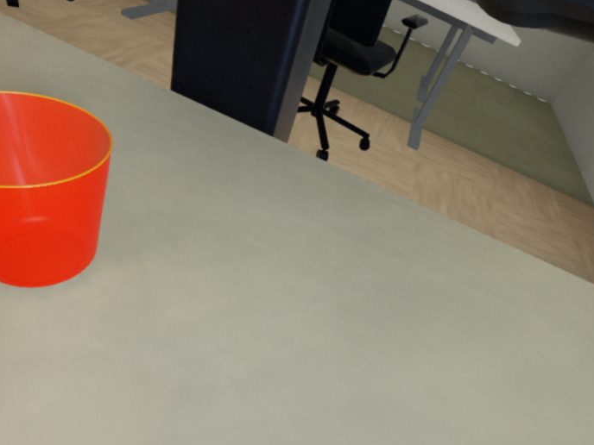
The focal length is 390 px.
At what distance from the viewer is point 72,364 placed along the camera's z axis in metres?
0.206

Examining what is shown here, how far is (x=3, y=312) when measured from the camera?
21.7 cm

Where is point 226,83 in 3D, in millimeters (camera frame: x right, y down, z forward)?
(-86, -174, 508)

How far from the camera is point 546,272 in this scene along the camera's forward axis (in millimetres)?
397

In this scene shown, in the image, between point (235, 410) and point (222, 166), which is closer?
point (235, 410)

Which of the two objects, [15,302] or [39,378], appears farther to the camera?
[15,302]

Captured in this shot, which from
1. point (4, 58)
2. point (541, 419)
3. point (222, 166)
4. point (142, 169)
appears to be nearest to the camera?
point (541, 419)

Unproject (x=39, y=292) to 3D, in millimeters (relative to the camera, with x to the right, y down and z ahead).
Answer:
(-144, 40, 230)

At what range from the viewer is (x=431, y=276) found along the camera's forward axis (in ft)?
1.105

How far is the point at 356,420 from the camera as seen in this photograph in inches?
8.70

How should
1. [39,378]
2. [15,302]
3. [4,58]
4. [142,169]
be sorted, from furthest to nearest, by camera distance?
[4,58], [142,169], [15,302], [39,378]

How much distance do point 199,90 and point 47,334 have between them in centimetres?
38.6

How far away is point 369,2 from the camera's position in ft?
4.624

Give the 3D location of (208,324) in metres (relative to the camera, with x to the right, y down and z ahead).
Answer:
(-0.054, 0.064, 0.243)

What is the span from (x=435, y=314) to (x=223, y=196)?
20.2 cm

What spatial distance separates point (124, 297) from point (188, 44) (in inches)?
14.29

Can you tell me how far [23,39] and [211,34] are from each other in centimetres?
18.6

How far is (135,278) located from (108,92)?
0.235m

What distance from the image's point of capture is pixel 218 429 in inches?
7.83

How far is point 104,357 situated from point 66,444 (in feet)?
0.142

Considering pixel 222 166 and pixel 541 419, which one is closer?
pixel 541 419

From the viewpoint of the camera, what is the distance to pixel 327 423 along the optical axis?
215mm

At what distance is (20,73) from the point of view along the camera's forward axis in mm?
384
